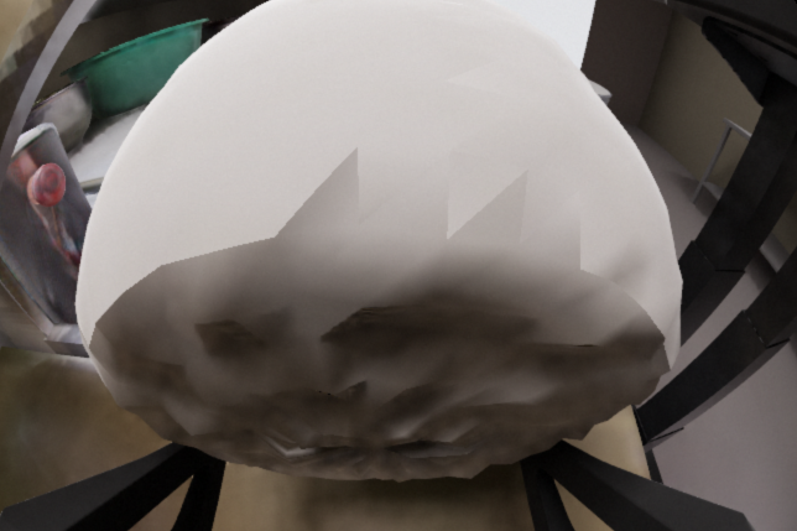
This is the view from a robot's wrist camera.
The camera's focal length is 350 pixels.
How far away does the red stop button sit from the point where this was shot? Use a full sentence. Answer: The z-distance from the camera to the red stop button is 17.7cm.
left or right of the gripper, the red stop button? Use a full sentence. Answer: From the hand's current position, the red stop button is to the left.
For alignment with the red stop button, how much vertical motion in the tool frame does the gripper need? Use a full sentence. Answer: In the gripper's own frame, the red stop button's up/down displacement from the approach line is 11.9cm up.
